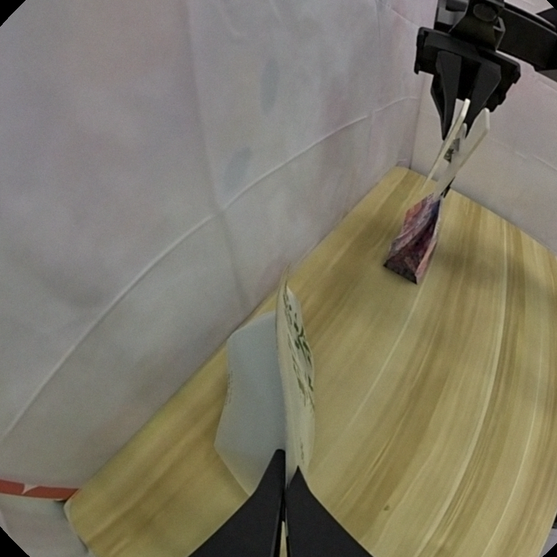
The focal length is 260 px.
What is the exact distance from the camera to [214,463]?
229 mm

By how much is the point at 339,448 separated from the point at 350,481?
42 millimetres

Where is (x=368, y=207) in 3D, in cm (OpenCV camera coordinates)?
(18.5, -14.6, 50.2)

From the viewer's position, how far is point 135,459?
22.2 cm

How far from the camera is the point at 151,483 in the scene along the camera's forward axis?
0.207m

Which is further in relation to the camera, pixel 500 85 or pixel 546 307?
pixel 546 307

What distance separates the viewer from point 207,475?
220 mm

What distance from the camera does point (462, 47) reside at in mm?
120

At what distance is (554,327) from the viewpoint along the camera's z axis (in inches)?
12.04

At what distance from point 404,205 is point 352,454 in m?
0.491

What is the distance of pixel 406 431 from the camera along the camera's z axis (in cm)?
24.4

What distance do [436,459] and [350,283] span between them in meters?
0.276

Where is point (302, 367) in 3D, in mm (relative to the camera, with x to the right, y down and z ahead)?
(18, 69, 193)

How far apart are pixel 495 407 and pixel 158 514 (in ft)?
1.460

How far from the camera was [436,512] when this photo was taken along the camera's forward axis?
174 millimetres

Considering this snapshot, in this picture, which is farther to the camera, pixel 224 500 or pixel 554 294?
pixel 554 294
